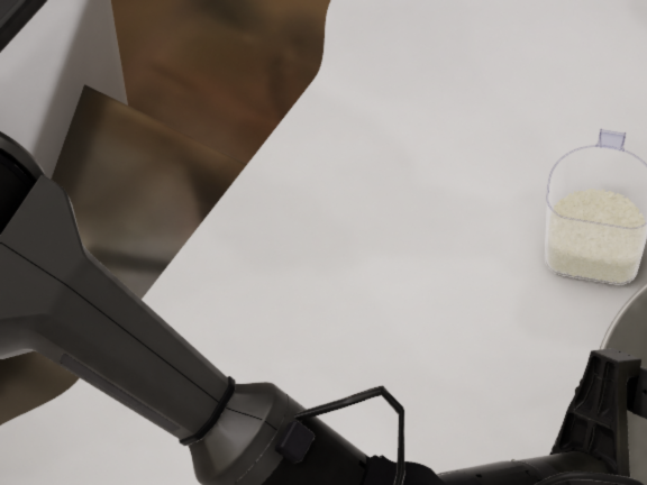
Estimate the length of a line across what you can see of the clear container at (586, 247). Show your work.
Physical size ≈ 9.9 cm
Edge pixels: (587, 279), (612, 131)
Size in pixels = sqrt((612 - 587)^2 + (279 - 131)^2) = 150 px
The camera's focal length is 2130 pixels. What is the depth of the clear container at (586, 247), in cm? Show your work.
Distance from the camera = focal length * physical size / size in pixels = 2130 * 9.9 / 150 = 140.6 cm
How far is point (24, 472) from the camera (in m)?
1.321
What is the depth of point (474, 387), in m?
1.361
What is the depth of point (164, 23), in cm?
246.3
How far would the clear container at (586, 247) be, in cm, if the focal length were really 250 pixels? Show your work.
Distance from the camera = focal length * physical size / size in pixels = 250 * 9.9 / 150 = 16.5 cm
